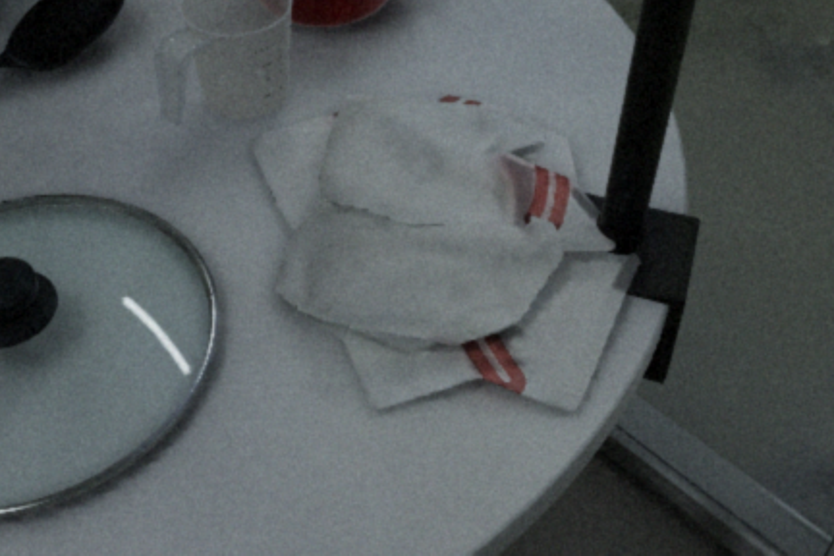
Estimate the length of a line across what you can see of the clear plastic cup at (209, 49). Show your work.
Physical size: about 9.9 cm
Edge pixels: (154, 52), (289, 45)
Apparent size = sqrt((289 - 154)^2 + (52 - 45)^2) = 135 px
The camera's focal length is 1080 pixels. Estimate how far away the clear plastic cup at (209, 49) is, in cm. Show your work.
Depth = focal length * physical size / apparent size = 1080 * 9.9 / 135 = 79.2 cm
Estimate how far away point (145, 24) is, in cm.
92.8
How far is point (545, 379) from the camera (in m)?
0.630
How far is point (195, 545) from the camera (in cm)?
56.9
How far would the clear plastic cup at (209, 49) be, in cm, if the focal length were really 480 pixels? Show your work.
Depth = focal length * physical size / apparent size = 480 * 9.9 / 135 = 35.2 cm
